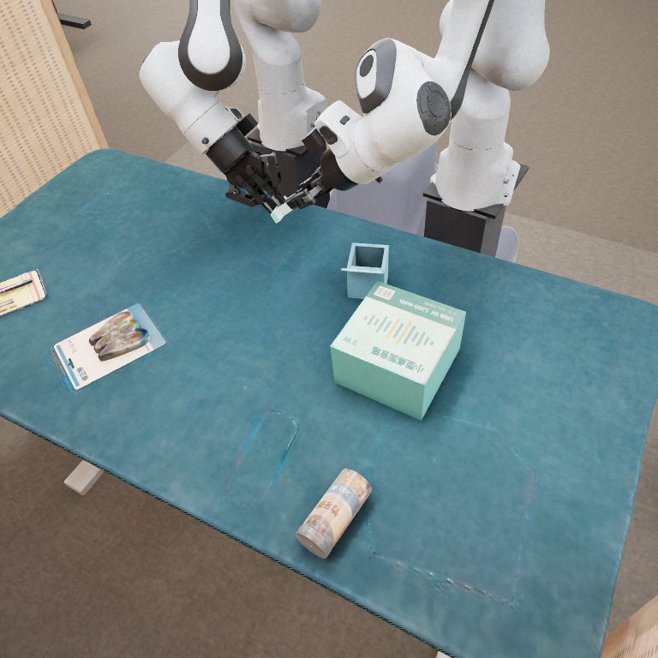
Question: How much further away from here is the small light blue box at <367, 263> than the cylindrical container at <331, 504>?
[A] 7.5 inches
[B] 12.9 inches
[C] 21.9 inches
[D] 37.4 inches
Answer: [B] 12.9 inches

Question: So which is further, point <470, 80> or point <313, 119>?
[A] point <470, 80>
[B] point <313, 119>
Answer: [B] point <313, 119>

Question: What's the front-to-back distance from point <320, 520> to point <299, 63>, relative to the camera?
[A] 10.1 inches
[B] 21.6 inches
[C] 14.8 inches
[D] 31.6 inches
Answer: [B] 21.6 inches

